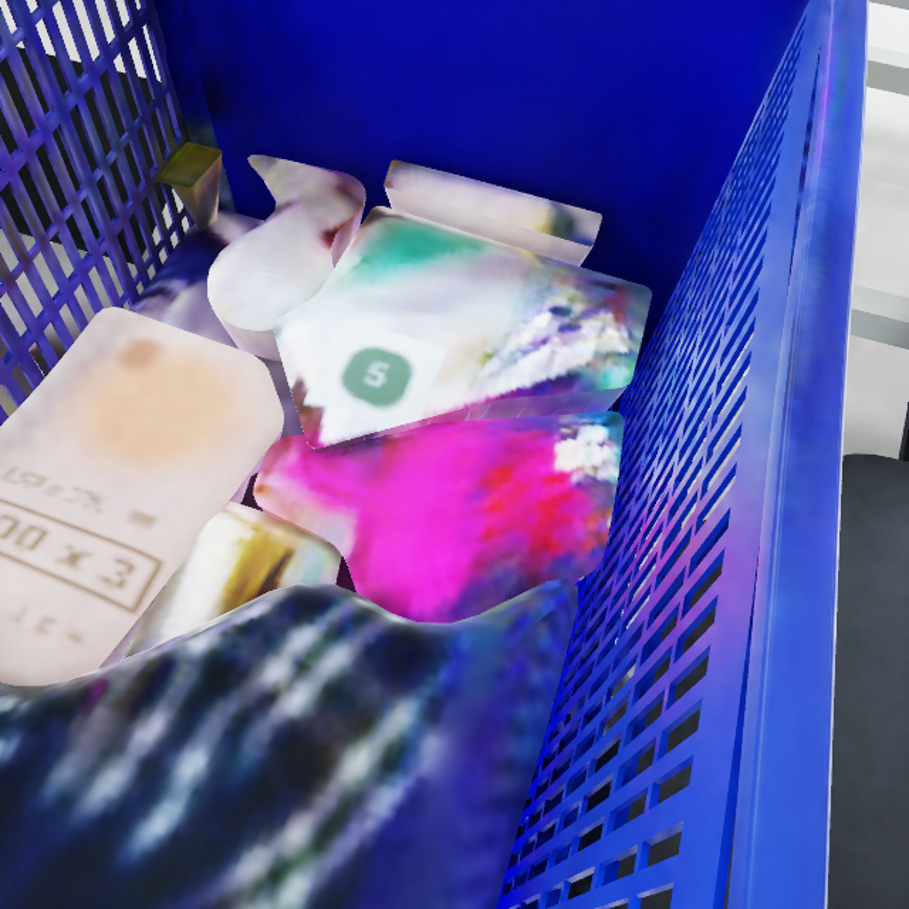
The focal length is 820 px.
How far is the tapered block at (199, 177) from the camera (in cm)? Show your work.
True size ~ 4.2 cm
Opposite edges: (177, 152), (218, 199)
Apparent size = sqrt((218 - 177)**2 + (199 - 152)**2) = 62 px
Distance from the camera = focal length * true size / apparent size = 820 * 4.2 / 62 = 55.5 cm
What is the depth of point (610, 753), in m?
0.636
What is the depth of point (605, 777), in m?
0.302
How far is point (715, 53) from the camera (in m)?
0.464
